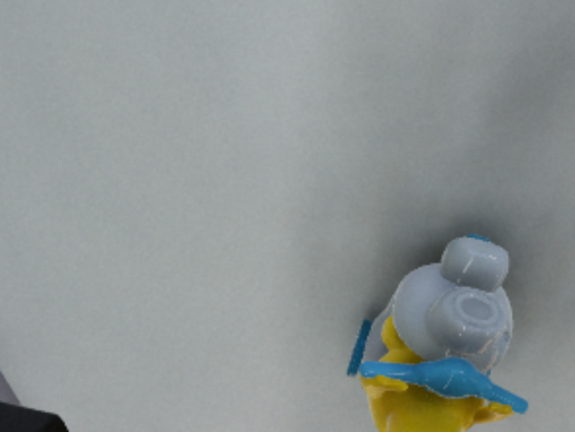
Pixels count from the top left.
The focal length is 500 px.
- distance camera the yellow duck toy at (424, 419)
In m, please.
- 0.144 metres
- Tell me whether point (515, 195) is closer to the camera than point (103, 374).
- yep
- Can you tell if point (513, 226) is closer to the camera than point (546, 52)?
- nope
